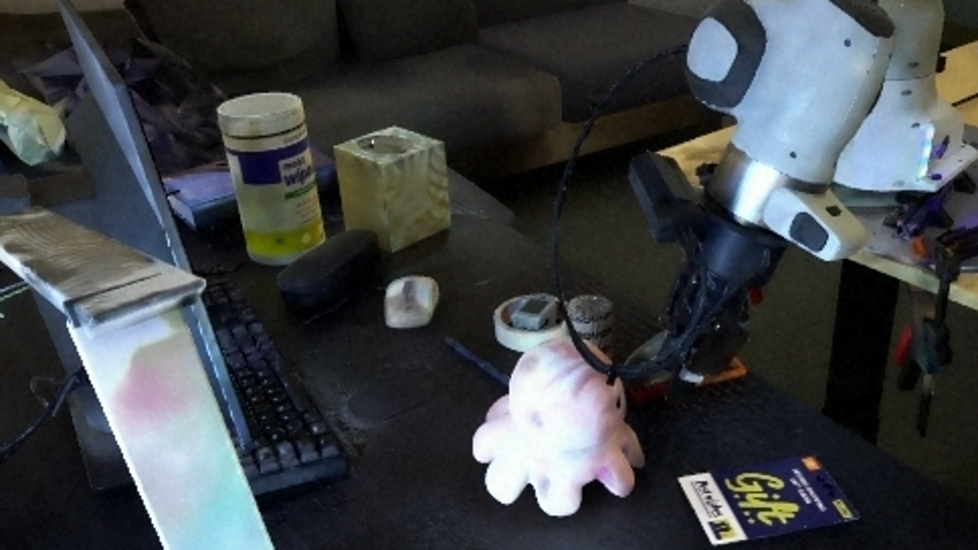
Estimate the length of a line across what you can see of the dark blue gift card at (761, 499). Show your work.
Physical span ~ 13.4 cm
Endpoints: (695, 512), (838, 486)
Span in the image = sqrt((838 - 695)**2 + (512 - 486)**2) = 145 px
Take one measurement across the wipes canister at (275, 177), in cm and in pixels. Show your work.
Physical span ~ 10.4 cm
Endpoints: (234, 186), (312, 170)
Span in the image = sqrt((312 - 234)**2 + (186 - 170)**2) = 80 px
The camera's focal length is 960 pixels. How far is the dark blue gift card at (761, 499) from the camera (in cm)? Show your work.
Distance = focal length * physical span / span in the image = 960 * 13.4 / 145 = 88.7 cm
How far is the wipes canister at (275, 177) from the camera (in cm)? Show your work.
Distance = focal length * physical span / span in the image = 960 * 10.4 / 80 = 124.8 cm
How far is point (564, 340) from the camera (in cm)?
84.8
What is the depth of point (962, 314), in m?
2.499
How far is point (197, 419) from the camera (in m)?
0.395
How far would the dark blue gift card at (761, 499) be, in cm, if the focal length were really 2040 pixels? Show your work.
Distance = focal length * physical span / span in the image = 2040 * 13.4 / 145 = 188.5 cm
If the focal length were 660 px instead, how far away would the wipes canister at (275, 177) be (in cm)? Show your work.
Distance = focal length * physical span / span in the image = 660 * 10.4 / 80 = 85.8 cm
